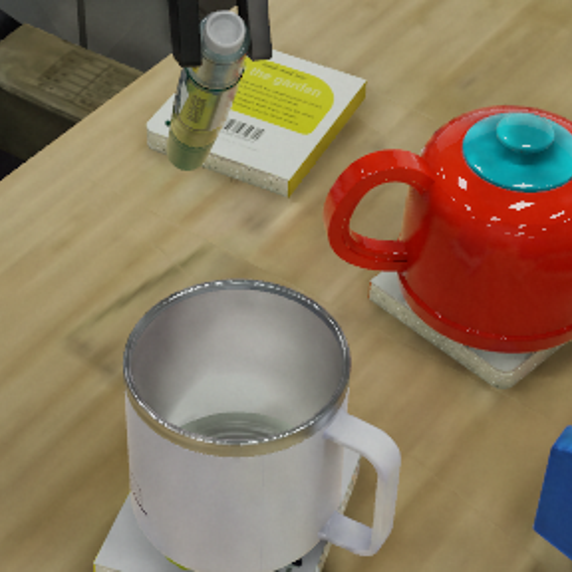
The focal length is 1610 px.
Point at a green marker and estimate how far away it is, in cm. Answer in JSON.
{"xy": [203, 118], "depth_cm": 57.9}
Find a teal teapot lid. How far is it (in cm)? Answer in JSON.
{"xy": [495, 143], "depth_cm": 75.6}
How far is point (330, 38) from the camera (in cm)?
97.5
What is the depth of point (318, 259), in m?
0.838
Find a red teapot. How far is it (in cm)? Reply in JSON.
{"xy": [471, 271], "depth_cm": 74.8}
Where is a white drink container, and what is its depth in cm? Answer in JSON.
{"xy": [207, 489], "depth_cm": 62.6}
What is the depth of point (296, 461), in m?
0.626
